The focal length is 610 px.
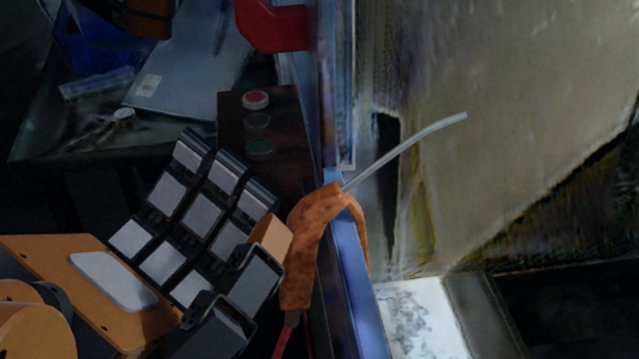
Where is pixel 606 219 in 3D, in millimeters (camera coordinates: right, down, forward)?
(310, 44, 661)

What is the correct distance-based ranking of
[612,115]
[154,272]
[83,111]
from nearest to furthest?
1. [154,272]
2. [612,115]
3. [83,111]

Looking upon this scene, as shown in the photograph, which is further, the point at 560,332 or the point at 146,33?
the point at 560,332

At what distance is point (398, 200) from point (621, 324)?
41.9 centimetres

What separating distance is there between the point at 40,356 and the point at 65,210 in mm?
837

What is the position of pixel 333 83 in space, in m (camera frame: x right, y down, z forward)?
(0.011, -0.072, 0.458)

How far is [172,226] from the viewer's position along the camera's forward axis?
0.57 meters

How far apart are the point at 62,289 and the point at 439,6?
13.49 inches

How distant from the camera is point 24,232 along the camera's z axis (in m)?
1.70

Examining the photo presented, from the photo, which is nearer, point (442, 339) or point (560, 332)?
point (442, 339)

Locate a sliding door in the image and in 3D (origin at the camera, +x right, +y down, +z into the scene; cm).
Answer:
(312, 36), at (-0.6, -10.9, 46.7)

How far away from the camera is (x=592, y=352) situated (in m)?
0.80

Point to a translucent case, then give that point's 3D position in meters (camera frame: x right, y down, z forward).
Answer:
(113, 81), at (-0.353, -0.168, 1.047)

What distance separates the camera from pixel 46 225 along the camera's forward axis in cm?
171.4

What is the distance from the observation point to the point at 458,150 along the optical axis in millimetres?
573

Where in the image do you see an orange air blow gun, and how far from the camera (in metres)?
(309, 209), 0.468 metres

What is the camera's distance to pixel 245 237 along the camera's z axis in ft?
1.73

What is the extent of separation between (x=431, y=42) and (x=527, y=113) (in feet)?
0.41

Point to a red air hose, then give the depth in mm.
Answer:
(278, 353), 584 mm

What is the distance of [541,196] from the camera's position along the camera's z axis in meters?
0.63

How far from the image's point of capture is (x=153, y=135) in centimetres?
93.7
